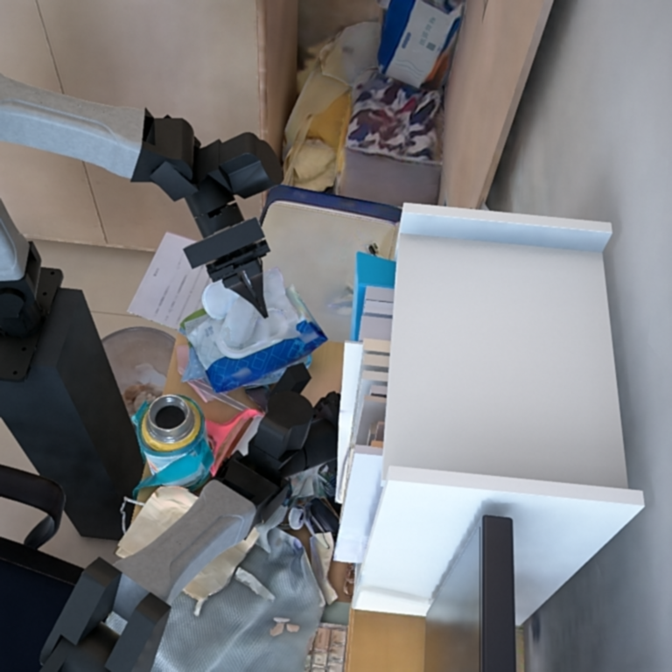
Which has the larger depth value, the monitor seen at <486, 641> or the flask seen at <171, 444>?

The flask.

I want to know how far the surface at <36, 498> is from the camera.

1.23 meters.

depth from camera for the surface at <318, 192>

1.54 meters.

Is the surface at <501, 399> or the surface at <133, 31> the nearer one?

The surface at <501, 399>.

Say which is nearer to the lens: the surface at <80, 514> or the surface at <35, 579>.

The surface at <35, 579>.

Guess how far the surface at <96, 298> is from the lens.

2.16 meters.

